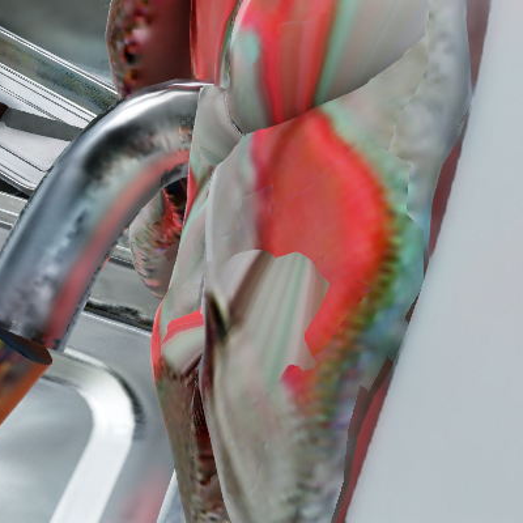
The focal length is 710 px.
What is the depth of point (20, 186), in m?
0.64
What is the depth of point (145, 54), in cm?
16.0
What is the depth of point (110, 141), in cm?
14.4
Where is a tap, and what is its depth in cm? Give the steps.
Position in the image: (110, 178)
Endpoints: (6, 332), (183, 78)
Apparent size = √((183 − 6)² + (332 − 78)²) = 310 px
True size ≈ 6.2 cm
Depth = focal length × true size / apparent size = 710 × 6.2 / 310 = 14.2 cm
